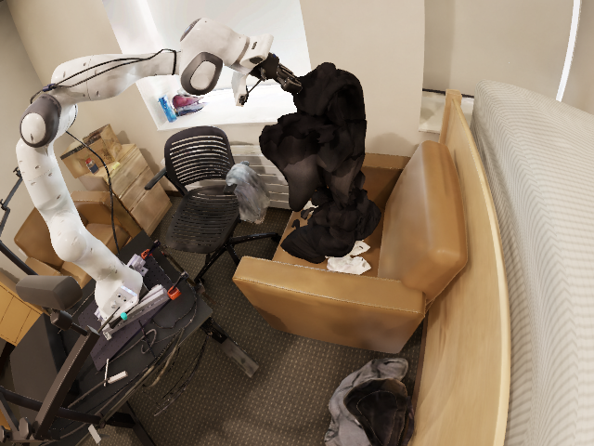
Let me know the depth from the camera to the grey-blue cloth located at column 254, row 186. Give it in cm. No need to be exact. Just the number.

136

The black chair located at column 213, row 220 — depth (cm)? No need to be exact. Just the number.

149

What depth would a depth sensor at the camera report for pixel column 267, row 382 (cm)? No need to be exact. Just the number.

126

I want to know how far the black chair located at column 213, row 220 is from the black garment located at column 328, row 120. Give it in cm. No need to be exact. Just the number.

101

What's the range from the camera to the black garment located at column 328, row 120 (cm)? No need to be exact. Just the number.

68

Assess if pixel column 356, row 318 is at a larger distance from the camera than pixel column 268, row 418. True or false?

false

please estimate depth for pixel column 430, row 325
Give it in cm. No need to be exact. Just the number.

104

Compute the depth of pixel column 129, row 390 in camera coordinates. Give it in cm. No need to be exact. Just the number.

62

